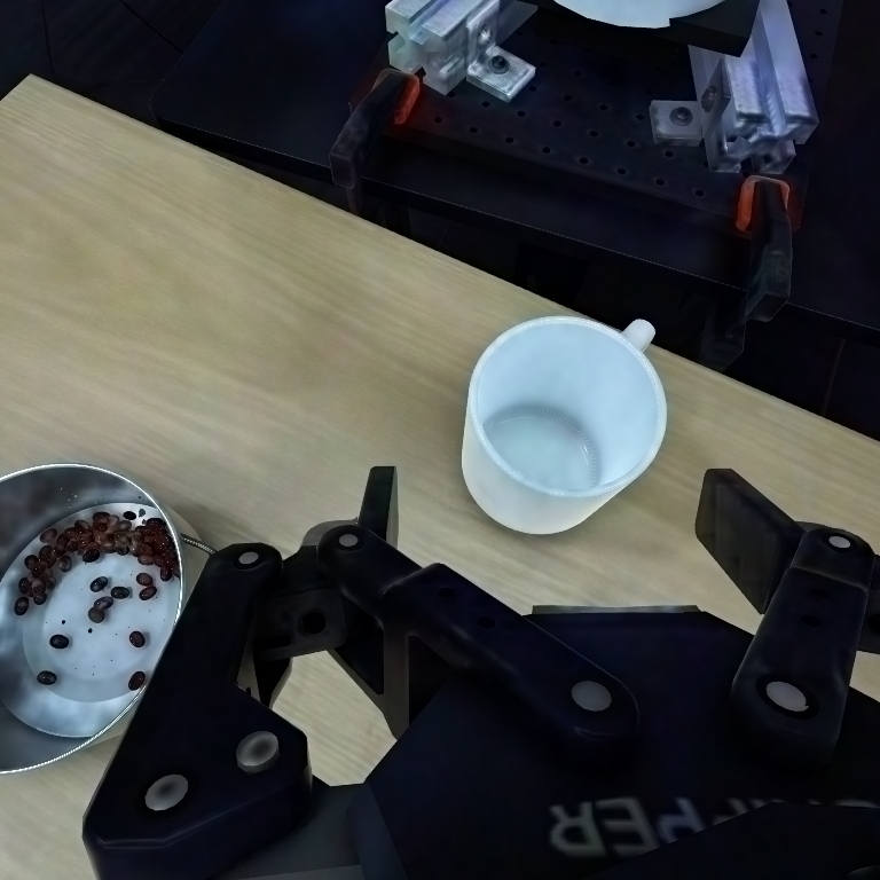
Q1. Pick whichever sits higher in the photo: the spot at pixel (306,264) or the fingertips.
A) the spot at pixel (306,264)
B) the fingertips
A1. A

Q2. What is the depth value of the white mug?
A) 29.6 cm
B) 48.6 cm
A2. A

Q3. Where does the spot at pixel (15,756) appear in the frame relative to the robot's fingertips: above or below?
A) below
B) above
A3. A

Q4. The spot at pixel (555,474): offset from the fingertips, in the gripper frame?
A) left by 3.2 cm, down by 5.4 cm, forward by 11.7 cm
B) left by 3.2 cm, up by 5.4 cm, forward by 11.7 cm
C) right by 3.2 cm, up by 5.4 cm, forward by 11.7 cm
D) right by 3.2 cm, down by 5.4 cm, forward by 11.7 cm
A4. D

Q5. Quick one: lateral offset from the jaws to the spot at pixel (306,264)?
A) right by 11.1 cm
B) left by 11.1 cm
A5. B

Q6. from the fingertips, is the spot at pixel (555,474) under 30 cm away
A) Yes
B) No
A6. A

